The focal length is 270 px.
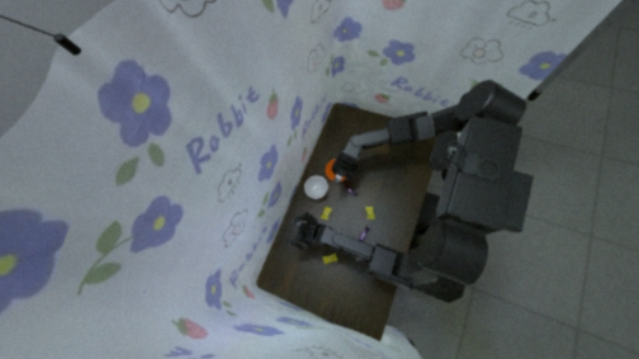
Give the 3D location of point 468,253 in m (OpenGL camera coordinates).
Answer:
(0.319, -0.156, -0.568)

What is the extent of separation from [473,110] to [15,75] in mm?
1537

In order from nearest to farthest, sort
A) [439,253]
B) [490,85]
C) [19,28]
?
1. [439,253]
2. [490,85]
3. [19,28]

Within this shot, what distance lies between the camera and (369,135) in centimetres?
105.9

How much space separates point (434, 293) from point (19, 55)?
2.172m

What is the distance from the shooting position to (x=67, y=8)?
3.422 ft

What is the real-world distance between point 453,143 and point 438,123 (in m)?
0.316

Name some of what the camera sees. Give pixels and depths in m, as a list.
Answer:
- white bowl [315,187]: 1.342 m

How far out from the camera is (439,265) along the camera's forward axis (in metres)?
0.584

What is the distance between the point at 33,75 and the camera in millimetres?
1013

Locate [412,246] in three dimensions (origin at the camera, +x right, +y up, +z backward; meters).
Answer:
(0.586, -0.418, -1.659)

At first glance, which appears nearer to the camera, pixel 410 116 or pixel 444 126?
pixel 444 126

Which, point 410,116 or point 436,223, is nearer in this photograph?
point 436,223

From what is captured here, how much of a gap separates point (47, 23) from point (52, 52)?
101 millimetres

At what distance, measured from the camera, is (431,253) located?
0.591 meters

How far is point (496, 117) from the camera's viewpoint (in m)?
0.673

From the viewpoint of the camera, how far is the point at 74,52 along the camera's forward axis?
0.954 ft

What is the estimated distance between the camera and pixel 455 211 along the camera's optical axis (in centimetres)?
59.8
